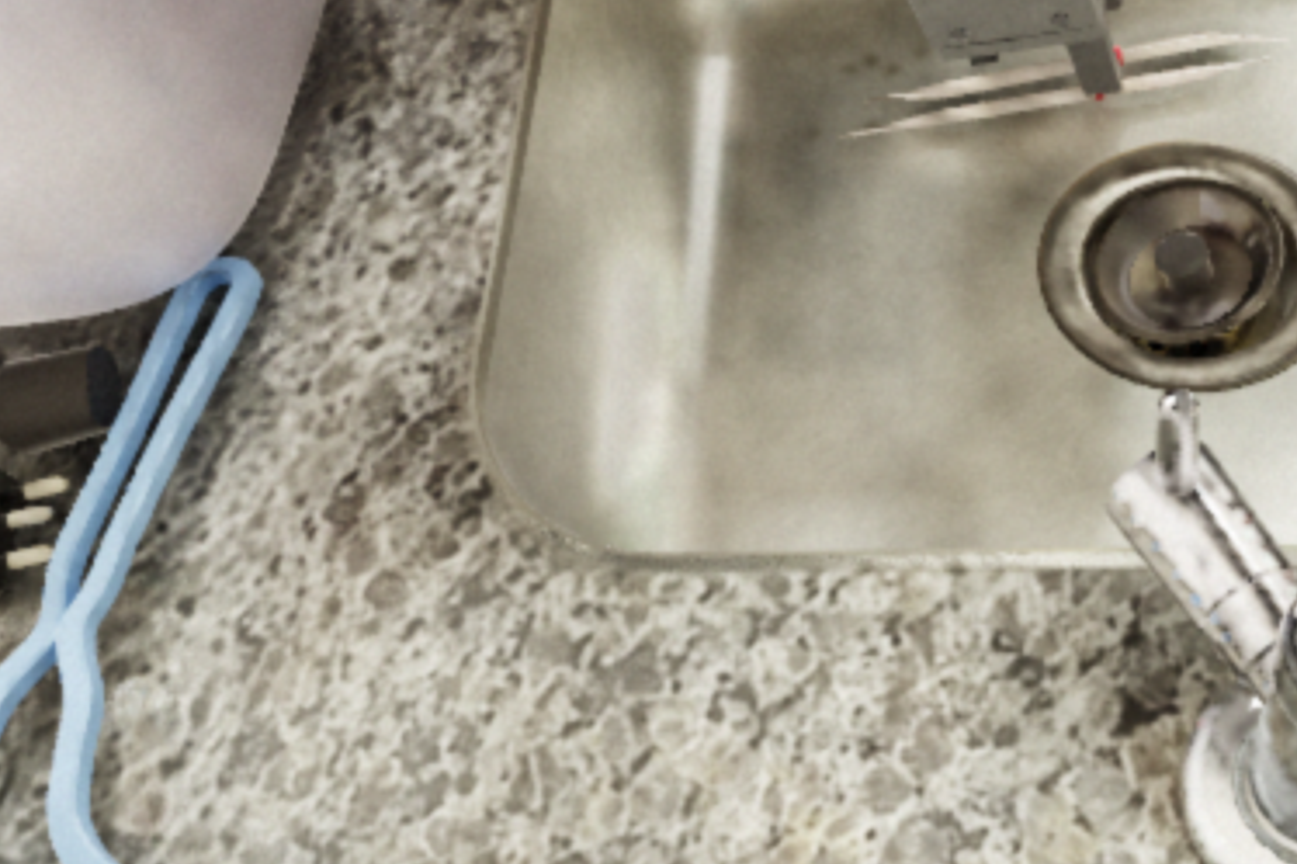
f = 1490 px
range to the metal sink strainer: 0.51 m
the metal sink strainer - width: 0.06 m
the black appliance plug at (74, 386) distance from lens: 0.37 m
